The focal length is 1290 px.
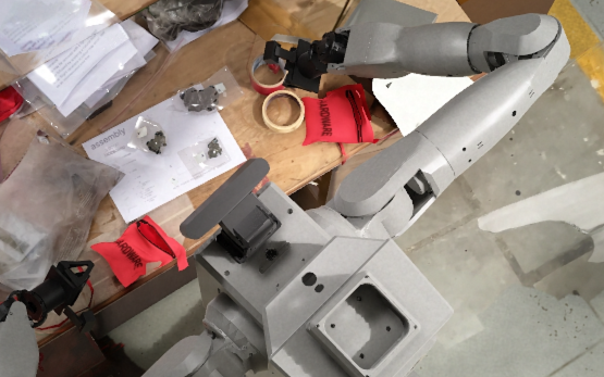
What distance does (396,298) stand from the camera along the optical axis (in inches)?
79.88

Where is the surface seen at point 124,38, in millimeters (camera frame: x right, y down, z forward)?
(-386, -327, 2804)

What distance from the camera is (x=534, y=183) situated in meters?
3.716

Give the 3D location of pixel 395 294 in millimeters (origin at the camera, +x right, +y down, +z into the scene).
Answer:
(147, 168, 2029)

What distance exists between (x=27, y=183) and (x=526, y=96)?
112.2cm

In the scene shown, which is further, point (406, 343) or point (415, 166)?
point (415, 166)

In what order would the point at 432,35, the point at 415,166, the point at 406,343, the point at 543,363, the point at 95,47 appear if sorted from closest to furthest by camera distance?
the point at 406,343 < the point at 415,166 < the point at 432,35 < the point at 95,47 < the point at 543,363

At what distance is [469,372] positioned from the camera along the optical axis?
355.5cm

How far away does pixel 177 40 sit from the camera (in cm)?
295.1

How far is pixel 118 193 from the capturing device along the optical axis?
284.2 centimetres

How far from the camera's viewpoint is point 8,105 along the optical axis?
2853 millimetres

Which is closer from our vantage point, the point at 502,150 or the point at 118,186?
the point at 118,186

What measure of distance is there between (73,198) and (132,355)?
874 millimetres

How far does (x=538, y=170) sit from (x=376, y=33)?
1.345 metres

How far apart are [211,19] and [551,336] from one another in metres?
1.369

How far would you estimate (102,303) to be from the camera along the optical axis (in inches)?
109.32

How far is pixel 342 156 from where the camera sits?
113.91 inches
